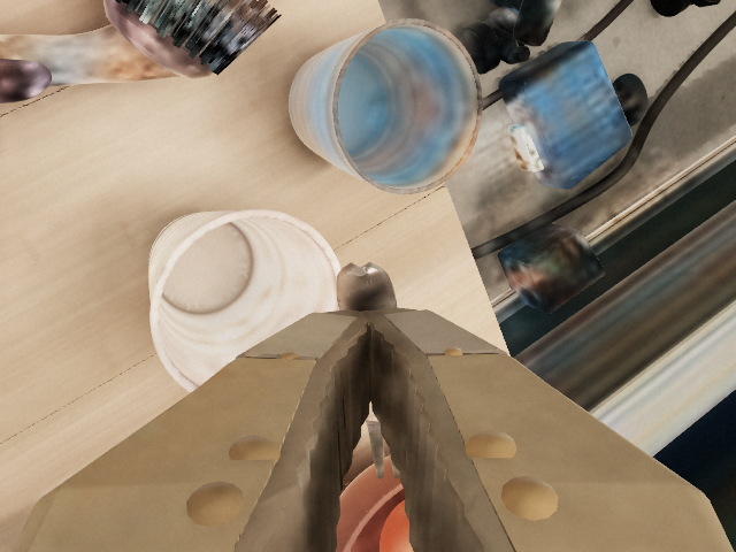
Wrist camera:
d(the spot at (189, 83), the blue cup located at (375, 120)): 11.1 centimeters
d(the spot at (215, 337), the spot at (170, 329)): 3.0 centimeters
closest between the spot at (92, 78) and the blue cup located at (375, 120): The spot at (92, 78)
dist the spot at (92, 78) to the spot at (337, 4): 14.8 centimeters
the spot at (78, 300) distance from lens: 38.9 centimeters
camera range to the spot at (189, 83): 38.9 centimeters
